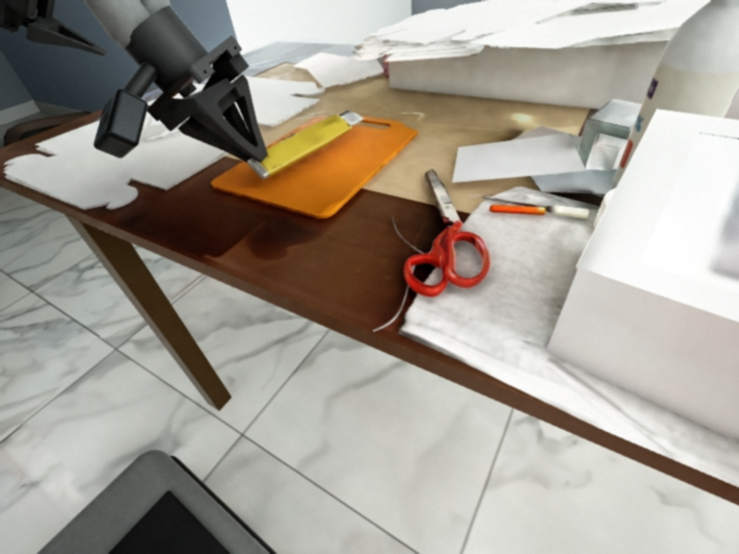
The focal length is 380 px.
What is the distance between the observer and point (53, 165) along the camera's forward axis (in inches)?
20.38

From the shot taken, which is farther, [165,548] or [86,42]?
[165,548]

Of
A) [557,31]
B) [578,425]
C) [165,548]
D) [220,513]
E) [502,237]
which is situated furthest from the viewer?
[220,513]

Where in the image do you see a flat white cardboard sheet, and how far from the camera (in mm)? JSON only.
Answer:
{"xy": [65, 172], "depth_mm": 498}

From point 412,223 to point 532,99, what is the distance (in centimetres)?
33.3

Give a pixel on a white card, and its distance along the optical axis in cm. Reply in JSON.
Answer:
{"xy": [552, 157], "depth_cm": 37.4}

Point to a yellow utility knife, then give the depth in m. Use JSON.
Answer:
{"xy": [306, 139], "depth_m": 0.445}

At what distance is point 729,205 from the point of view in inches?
7.23

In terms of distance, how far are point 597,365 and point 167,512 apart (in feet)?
2.668

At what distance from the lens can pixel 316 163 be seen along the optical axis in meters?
0.456

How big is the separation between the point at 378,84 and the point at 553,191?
0.432 meters

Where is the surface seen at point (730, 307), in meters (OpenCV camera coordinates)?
(0.153, 0.013, 0.162)

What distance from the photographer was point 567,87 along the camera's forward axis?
51.1 centimetres

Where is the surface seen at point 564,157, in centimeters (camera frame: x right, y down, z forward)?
(18.9, -11.6, 36.9)

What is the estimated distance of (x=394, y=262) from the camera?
32.2cm

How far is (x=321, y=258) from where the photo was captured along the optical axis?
1.096ft

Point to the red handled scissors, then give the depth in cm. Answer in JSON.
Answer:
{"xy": [442, 254], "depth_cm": 29.8}

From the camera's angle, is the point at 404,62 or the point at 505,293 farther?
the point at 404,62

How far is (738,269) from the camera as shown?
169 millimetres

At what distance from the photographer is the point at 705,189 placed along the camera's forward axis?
0.191 meters

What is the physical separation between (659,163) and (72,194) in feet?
1.865
